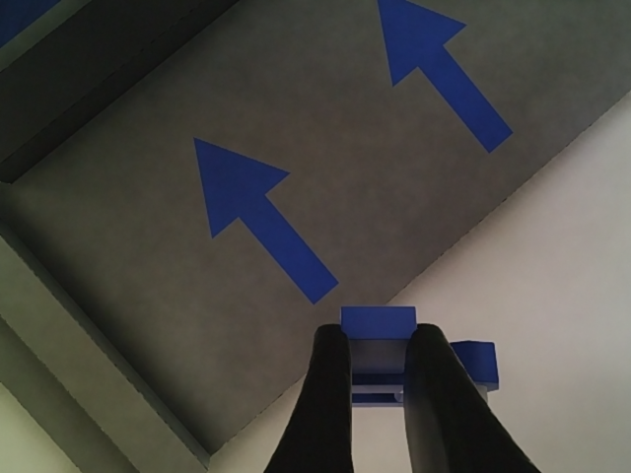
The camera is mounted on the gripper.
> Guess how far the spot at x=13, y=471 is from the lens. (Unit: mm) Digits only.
201
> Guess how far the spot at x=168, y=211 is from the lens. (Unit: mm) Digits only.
198
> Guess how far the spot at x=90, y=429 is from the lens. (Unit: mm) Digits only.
195
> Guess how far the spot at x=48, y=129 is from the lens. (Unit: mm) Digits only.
177
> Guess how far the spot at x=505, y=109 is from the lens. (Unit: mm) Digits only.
208
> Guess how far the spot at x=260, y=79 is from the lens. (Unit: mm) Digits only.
201
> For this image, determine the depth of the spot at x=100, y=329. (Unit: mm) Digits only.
195
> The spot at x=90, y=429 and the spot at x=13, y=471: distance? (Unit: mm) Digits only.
29
